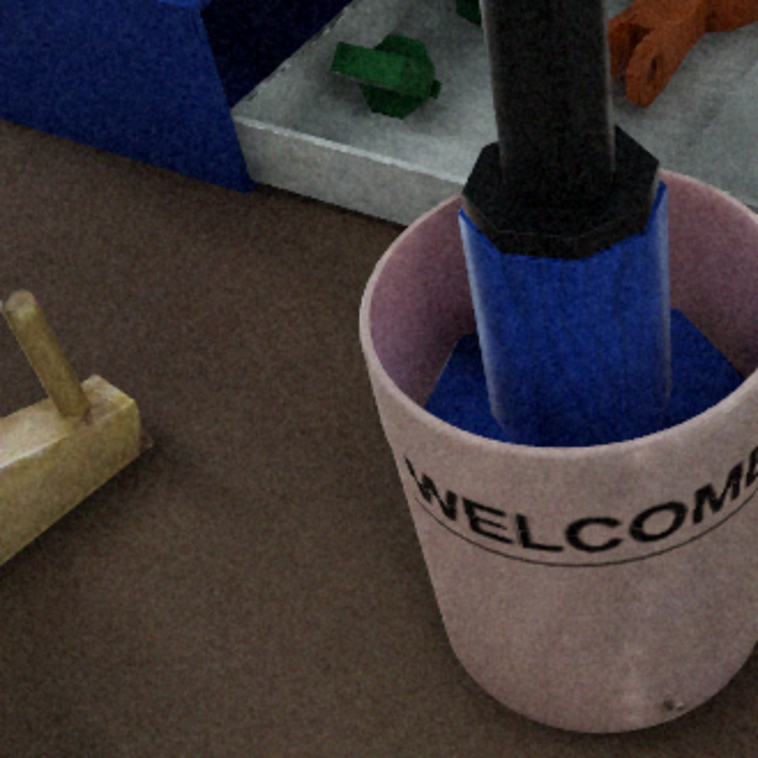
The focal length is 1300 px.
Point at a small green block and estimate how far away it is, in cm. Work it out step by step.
Location: (402, 61)
Opposite edges: (331, 60), (439, 87)
Size in the image = √((439 - 331)² + (87 - 60)²) = 111 px
Real size ≈ 3.9 cm
Depth = focal length · real size / size in the image = 1300 · 3.9 / 111 = 45.7 cm
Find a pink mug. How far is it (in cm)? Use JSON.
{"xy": [581, 549], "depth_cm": 23.3}
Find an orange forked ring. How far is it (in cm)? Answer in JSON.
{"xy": [660, 21], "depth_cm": 44.2}
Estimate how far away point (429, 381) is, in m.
0.283
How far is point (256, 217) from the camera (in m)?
0.430
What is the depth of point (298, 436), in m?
0.359
